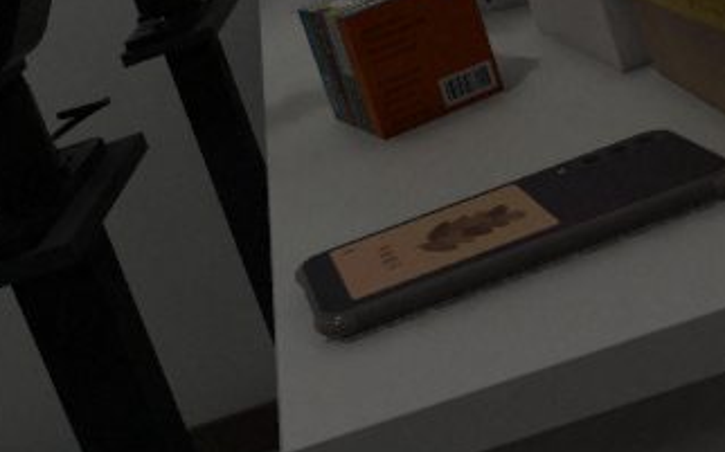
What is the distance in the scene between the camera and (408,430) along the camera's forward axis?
43.0 centimetres

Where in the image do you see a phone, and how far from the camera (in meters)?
(489,228), 0.526 meters

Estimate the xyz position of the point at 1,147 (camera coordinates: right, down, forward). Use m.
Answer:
(-0.202, -0.044, 0.746)

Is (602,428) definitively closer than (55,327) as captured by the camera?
Yes

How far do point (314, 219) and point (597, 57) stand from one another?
0.199m

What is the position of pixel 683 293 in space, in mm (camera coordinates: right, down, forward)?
(103, 22, 444)

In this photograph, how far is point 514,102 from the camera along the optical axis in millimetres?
729

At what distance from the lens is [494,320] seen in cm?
47.2

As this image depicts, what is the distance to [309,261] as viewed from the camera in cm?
55.9

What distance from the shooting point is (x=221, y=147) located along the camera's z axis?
4.591 ft

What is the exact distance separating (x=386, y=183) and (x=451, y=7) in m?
0.125

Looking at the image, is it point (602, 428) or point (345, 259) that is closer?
point (602, 428)

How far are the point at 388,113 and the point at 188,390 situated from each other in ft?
4.474

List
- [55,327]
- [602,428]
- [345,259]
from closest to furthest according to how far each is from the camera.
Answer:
[602,428], [345,259], [55,327]

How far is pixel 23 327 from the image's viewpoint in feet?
6.517

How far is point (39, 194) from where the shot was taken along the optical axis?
757 millimetres

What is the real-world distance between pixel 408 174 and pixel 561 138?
0.077m

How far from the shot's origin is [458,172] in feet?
2.118
